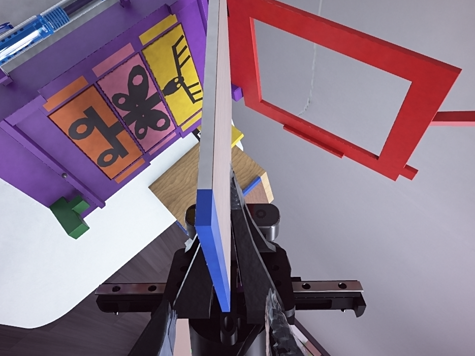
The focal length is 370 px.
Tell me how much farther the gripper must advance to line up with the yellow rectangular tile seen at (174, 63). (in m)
about 0.204 m
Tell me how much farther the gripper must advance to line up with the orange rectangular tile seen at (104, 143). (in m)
about 0.168 m
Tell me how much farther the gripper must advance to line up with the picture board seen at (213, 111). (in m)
about 0.030 m
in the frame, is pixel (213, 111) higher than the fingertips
yes
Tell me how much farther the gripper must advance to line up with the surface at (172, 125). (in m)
about 0.214 m
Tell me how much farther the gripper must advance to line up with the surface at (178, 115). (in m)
about 0.217 m
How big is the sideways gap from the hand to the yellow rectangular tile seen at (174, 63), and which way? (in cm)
left: 4.5 cm
